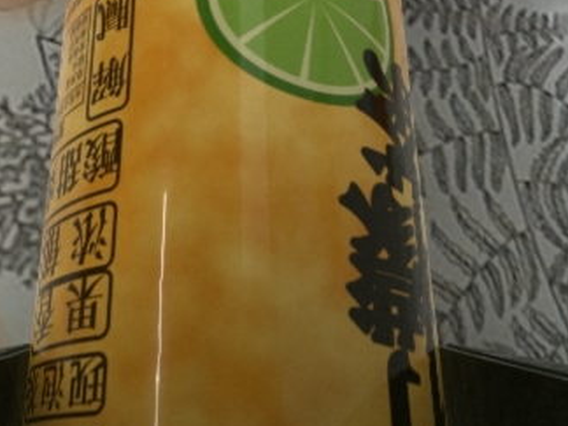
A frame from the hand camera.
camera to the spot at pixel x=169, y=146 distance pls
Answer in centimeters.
9.8
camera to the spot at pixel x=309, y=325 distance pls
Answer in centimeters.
9.1
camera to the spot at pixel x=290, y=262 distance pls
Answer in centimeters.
9.3
